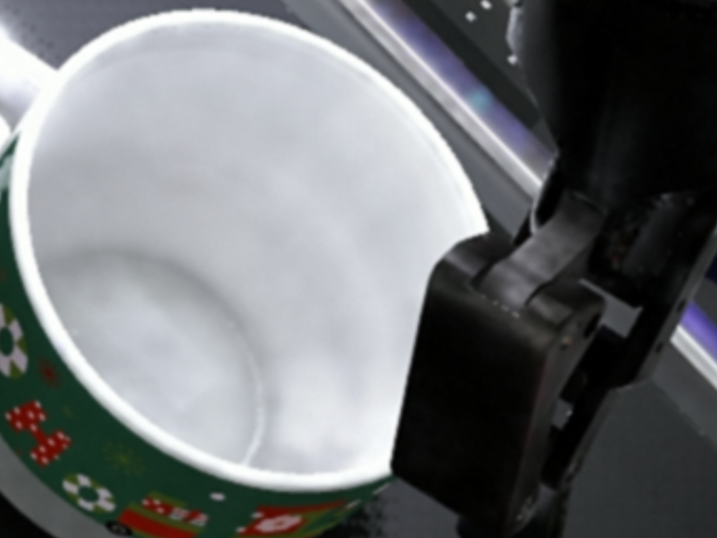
* **camera depth of the spot at (195, 243):** 801 millimetres
* **farther from viewpoint the spot at (386, 222) vs the spot at (490, 258):** The spot at (386, 222)
* **lens-to-spot at (652, 469) distance:** 852 millimetres
* **distance from camera to the spot at (157, 241):** 799 millimetres
* **estimated depth of the spot at (239, 243):** 801 millimetres
* **lens-to-spot at (380, 323) distance:** 783 millimetres
